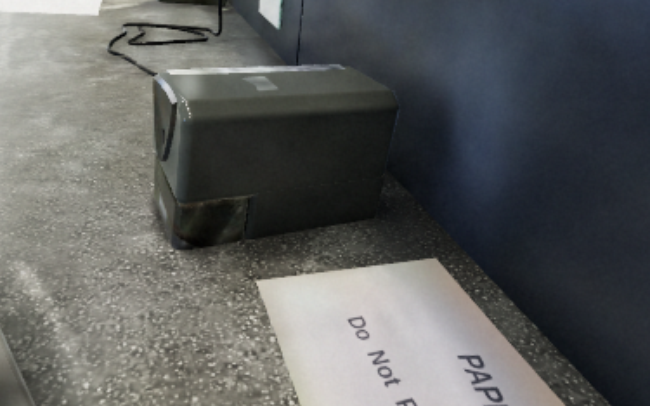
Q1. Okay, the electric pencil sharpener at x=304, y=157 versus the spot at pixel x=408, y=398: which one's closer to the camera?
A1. The spot at pixel x=408, y=398.

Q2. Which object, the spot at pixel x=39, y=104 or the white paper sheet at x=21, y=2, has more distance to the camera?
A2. The white paper sheet at x=21, y=2.

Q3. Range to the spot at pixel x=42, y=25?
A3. 774 mm.

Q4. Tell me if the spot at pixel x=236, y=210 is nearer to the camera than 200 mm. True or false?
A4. False.

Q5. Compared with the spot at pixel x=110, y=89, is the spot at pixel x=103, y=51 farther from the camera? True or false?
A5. True.

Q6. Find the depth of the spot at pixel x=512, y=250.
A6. 321 mm.

